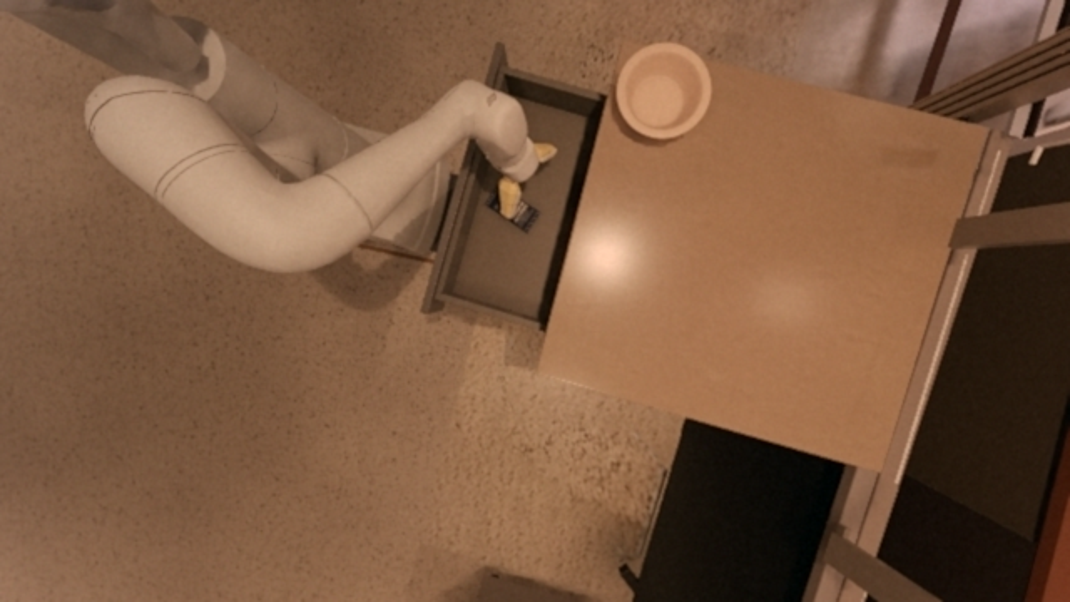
What's the depth to the bowl? Round it.
Answer: The bowl sits 67 cm from the camera.
how wide the bowl is? Round it.
Answer: In reality, the bowl is 16 cm wide.
